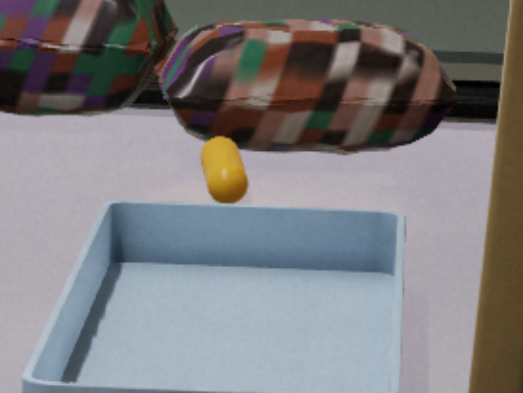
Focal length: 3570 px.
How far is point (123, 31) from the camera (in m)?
1.335
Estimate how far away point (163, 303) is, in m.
1.042
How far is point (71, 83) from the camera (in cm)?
134.7
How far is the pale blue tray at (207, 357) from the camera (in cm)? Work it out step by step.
Real size ~ 9.2 cm
Edge pixels: (42, 334), (402, 348)
Apparent size = sqrt((402 - 42)**2 + (348 - 334)**2) = 360 px
Distance from the camera = focal length * real size / apparent size = 3570 * 9.2 / 360 = 91.2 cm
